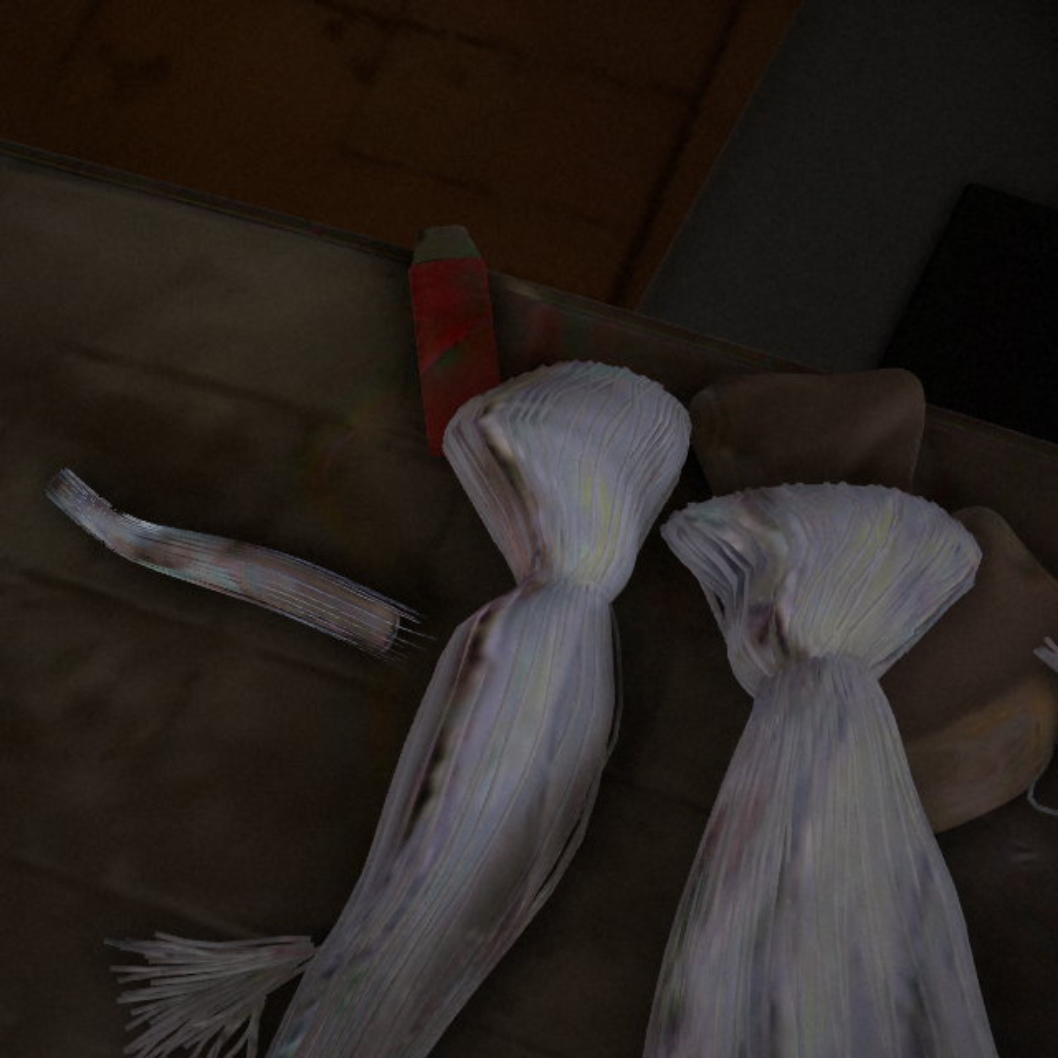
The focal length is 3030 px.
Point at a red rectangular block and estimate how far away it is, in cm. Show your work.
Position in the image: (453, 343)
Edge pixels: (416, 343), (493, 335)
Span in the image = √((493 - 416)² + (343 - 335)²) = 77 px
Physical span ≈ 2.5 cm
Depth = focal length · physical span / span in the image = 3030 · 2.5 / 77 = 98.4 cm
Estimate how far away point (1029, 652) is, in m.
0.89
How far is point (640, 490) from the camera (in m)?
0.90
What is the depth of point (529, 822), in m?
0.85
